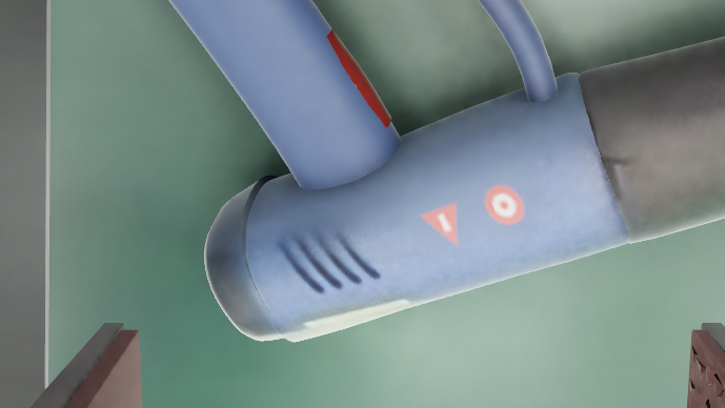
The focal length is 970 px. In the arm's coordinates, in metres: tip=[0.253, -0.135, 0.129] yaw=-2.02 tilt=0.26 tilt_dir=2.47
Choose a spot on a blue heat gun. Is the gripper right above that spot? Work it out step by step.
Blue heat gun: at (585, 133)
Spot straight below the gripper: (434, 8)
Offset right in the picture ≈ 0.049 m
Offset up in the picture ≈ -0.019 m
Picture right, in the arm's axes = (cos(yaw), sin(yaw)) = (cos(-2.02), sin(-2.02)) = (-0.434, -0.901)
Picture up, in the arm's axes = (-sin(yaw), cos(yaw)) = (0.901, -0.434)
Move = offset right · picture right + offset up · picture up = 0.049 · (-0.434, -0.901) + (-0.019) · (0.901, -0.434) = (-0.038, -0.036) m
Goal = tip + move = (0.253, -0.135) + (-0.038, -0.036) = (0.215, -0.171) m
Distance to move = √((-0.038)² + (-0.036)²) = 0.052 m
Lined up (within 0.02 m)? 0.052 ≥ 0.02, so no
